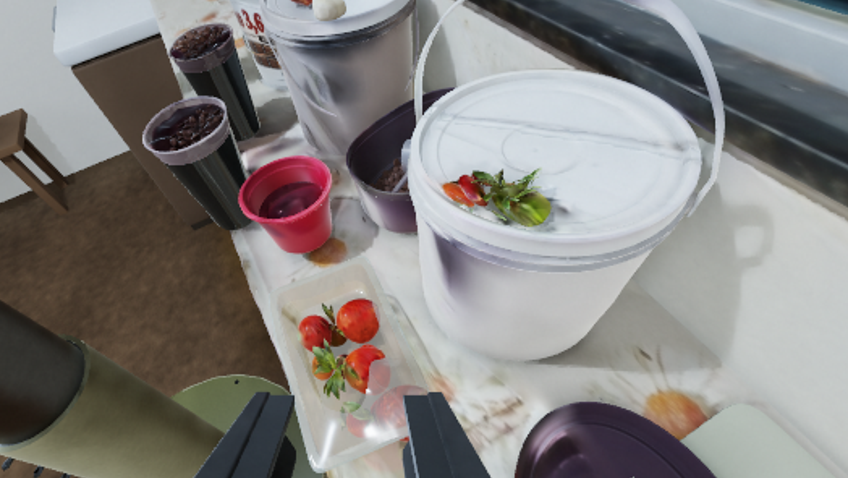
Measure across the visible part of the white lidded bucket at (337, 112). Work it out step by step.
True size ~ 17.1 cm
Edges: (288, 88), (415, 63)
Size in pixels = sqrt((415 - 288)**2 + (88 - 63)**2) = 129 px
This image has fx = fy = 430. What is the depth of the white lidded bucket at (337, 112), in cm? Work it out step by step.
Depth = focal length * true size / size in pixels = 430 * 17.1 / 129 = 57.0 cm
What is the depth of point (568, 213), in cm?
25.7
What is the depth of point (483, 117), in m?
0.328
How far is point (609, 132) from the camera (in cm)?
29.7
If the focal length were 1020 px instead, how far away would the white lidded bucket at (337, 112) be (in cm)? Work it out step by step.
Depth = focal length * true size / size in pixels = 1020 * 17.1 / 129 = 135.2 cm
